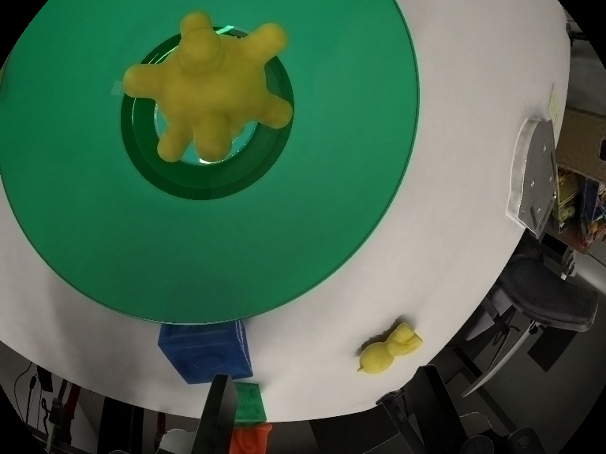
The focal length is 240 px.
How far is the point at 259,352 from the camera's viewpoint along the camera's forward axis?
217mm

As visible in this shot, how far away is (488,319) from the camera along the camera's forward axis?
102.6cm

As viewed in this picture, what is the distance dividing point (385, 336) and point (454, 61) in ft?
1.057

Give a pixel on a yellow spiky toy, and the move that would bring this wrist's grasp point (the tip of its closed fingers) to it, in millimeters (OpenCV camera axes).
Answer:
(212, 109), offset (-42, -104, -15)

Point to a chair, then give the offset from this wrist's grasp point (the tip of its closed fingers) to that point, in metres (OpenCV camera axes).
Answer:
[525,284], offset (1.112, 0.230, 0.691)

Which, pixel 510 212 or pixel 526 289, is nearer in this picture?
pixel 510 212

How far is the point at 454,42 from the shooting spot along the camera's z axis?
0.135 meters

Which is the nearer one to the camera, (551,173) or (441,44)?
(441,44)

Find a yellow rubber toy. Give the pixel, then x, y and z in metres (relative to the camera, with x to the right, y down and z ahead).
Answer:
(403,343), at (0.124, 0.144, 0.248)

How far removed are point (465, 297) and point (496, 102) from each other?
0.297 meters

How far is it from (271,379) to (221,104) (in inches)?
11.44

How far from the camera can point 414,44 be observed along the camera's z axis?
0.130 meters

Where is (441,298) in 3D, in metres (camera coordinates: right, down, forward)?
(0.195, 0.101, 0.282)

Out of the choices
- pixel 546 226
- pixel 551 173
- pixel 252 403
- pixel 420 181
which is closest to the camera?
pixel 420 181

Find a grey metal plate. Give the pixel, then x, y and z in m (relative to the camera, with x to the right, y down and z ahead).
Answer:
(531, 199), at (0.356, -0.044, 0.242)

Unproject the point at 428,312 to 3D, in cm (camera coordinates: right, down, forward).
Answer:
(17.9, 12.2, 28.6)

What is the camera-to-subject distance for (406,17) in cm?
11.9

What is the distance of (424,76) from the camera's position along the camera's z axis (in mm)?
144

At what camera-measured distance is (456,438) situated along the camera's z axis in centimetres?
4.1

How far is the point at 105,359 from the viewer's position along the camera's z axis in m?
0.168

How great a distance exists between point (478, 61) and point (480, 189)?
144mm
